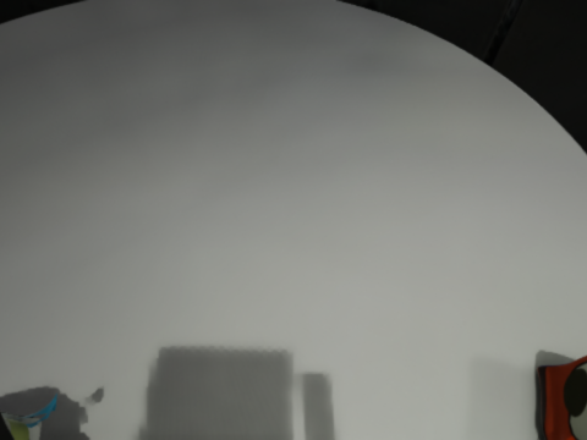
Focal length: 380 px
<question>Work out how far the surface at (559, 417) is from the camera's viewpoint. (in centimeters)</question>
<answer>27.8 centimeters</answer>
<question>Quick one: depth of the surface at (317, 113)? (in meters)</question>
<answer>0.503 meters</answer>
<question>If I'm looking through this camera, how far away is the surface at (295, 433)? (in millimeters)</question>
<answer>298 millimeters</answer>
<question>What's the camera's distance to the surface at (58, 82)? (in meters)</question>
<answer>0.537 meters</answer>
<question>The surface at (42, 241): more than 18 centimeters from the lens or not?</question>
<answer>yes</answer>
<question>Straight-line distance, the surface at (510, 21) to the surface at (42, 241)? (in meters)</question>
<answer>1.070 meters</answer>
